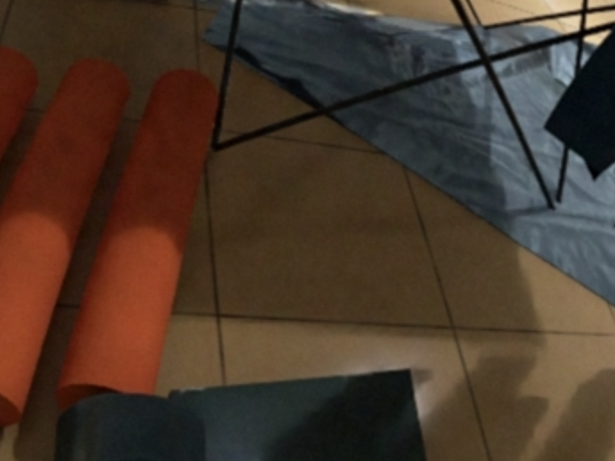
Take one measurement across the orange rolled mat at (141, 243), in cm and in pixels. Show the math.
Physical size: about 8.4 cm
Edge pixels: (104, 233), (182, 254)
Size in pixels = sqrt((182 - 104)^2 + (254 - 233)^2) = 81 px
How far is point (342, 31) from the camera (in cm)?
119.5
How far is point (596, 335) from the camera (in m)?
0.97
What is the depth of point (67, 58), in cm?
94.8
